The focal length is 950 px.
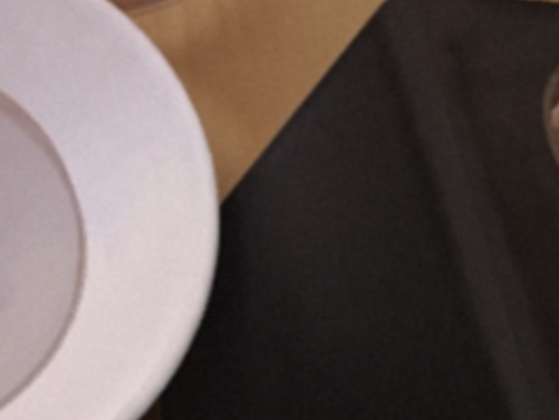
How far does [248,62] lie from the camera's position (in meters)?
0.232

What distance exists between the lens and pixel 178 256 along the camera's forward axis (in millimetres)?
155

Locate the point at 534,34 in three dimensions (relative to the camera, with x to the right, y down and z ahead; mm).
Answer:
(32, -23, 128)

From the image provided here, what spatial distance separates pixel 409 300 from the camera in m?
0.114

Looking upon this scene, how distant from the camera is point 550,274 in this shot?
10.7 cm

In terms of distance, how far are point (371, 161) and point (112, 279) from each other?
5.9 cm

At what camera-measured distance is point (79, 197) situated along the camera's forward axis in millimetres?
175

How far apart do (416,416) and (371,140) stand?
3.6 centimetres

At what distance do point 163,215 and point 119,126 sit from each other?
22 mm

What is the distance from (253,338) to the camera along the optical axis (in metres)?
0.146

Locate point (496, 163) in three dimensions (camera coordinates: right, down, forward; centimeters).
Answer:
(2.4, -0.5, 11.4)

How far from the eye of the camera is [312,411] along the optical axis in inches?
5.06

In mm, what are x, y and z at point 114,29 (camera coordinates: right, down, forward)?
(-30, -33, 169)

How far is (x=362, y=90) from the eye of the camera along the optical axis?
0.129 metres

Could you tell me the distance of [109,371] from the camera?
0.149 m

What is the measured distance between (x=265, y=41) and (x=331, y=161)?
0.110 meters
